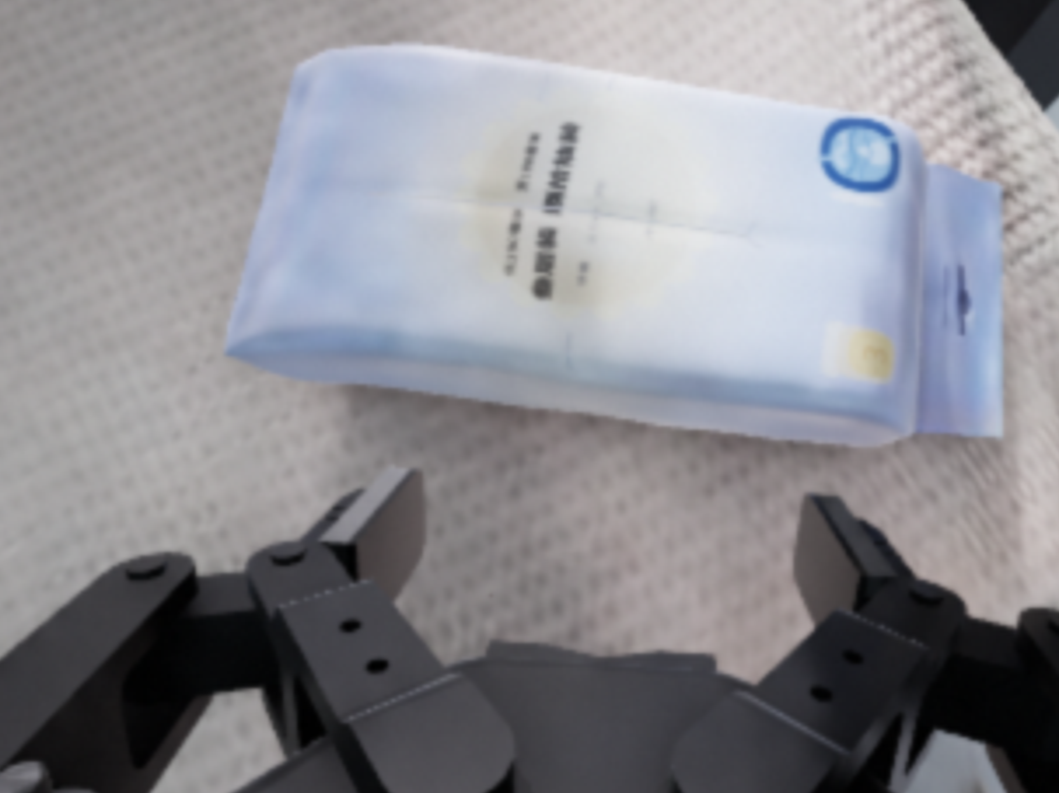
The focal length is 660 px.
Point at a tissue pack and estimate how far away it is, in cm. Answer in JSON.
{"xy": [410, 214], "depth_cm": 20.5}
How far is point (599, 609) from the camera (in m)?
0.245
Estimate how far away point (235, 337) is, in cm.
21.1
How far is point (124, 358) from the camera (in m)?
0.260
